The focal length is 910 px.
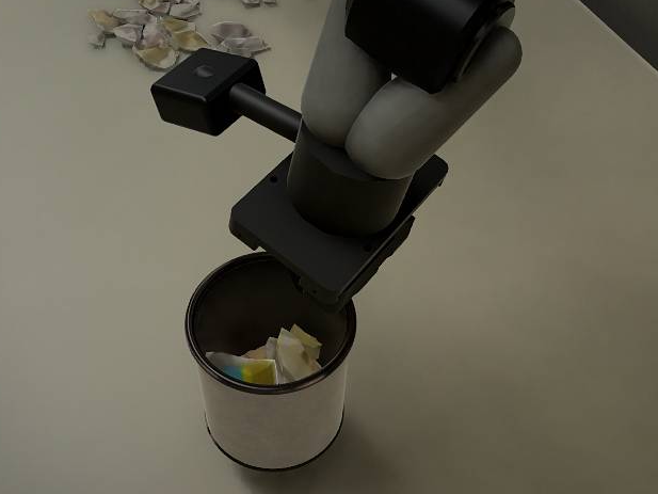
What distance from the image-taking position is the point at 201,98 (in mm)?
438

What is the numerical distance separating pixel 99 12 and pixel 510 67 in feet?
1.91

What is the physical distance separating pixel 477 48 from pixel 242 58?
14.4cm

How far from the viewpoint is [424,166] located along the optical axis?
1.519 feet

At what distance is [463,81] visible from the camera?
36.8cm

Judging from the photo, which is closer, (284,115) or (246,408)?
(284,115)

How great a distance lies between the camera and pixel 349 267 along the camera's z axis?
1.388 feet

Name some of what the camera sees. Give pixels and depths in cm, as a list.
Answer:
- pale pinkish-grey fragment [156, 32]: 83.2 cm

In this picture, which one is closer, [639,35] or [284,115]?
[284,115]

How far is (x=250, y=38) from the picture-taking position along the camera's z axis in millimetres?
830

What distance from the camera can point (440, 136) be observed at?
38.3 cm

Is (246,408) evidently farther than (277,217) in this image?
Yes

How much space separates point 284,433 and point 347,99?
20.4 cm

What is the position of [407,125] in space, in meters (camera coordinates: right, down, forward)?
(0.033, -0.050, 0.378)

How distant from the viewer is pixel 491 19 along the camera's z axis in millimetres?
355

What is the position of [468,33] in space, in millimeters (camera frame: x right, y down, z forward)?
(54, -82, 350)

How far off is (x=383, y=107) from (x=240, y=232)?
96 millimetres

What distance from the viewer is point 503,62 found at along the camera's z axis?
0.36 meters
